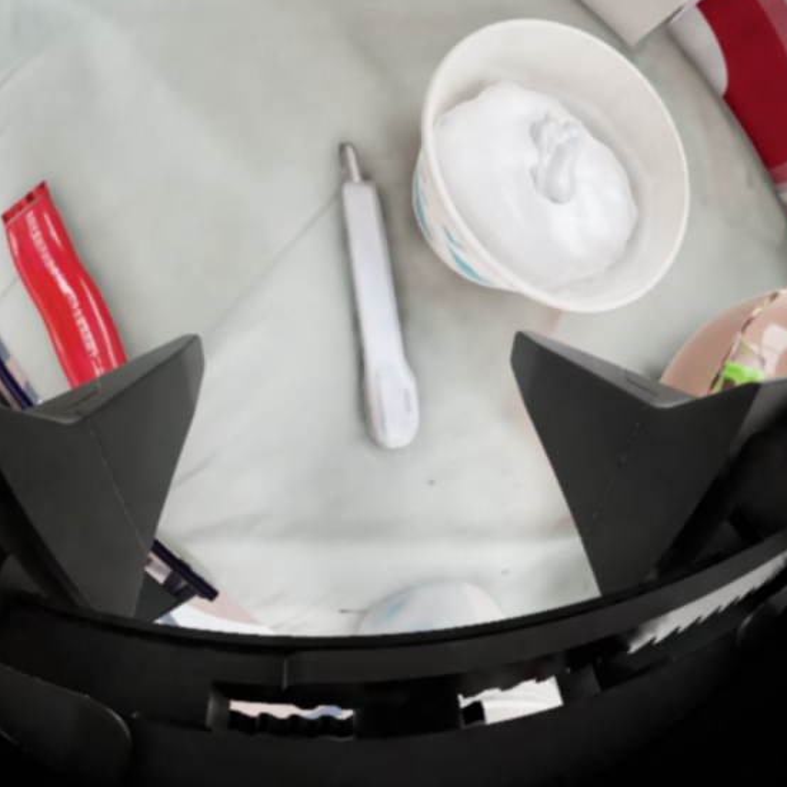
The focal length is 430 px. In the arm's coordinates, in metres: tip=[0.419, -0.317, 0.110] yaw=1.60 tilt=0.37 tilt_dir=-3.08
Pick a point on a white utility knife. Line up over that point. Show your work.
White utility knife: pixel (366, 226)
Where the gripper would land: (350, 326)
Offset right in the picture ≈ 0.008 m
Offset up in the picture ≈ 0.047 m
Picture right, in the arm's axes = (cos(yaw), sin(yaw)) = (cos(1.60), sin(1.60)) = (-0.029, 1.000)
Picture up, in the arm's axes = (-sin(yaw), cos(yaw)) = (-1.000, -0.029)
Move = offset right * picture right + offset up * picture up = 0.008 * (-0.029, 1.000) + 0.047 * (-1.000, -0.029) = (-0.047, 0.007) m
Target = tip + move = (0.419, -0.317) + (-0.047, 0.007) = (0.372, -0.310) m
Distance to move = sqrt((-0.047)^2 + 0.007^2) = 0.048 m
Lined up before moving (within 0.02 m)? 0.048 >= 0.02, so no
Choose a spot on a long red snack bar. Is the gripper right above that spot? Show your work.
Long red snack bar: pixel (30, 224)
Where the gripper would land: (350, 326)
Offset right in the picture ≈ -0.168 m
Offset up in the picture ≈ 0.058 m
Picture right, in the arm's axes = (cos(yaw), sin(yaw)) = (cos(1.60), sin(1.60)) = (-0.029, 1.000)
Picture up, in the arm's axes = (-sin(yaw), cos(yaw)) = (-1.000, -0.029)
Move = offset right * picture right + offset up * picture up = -0.168 * (-0.029, 1.000) + 0.058 * (-1.000, -0.029) = (-0.053, -0.170) m
Target = tip + move = (0.419, -0.317) + (-0.053, -0.170) = (0.366, -0.487) m
Distance to move = sqrt((-0.053)^2 + (-0.170)^2) = 0.178 m
Lined up (within 0.02 m)? 0.178 >= 0.02, so no
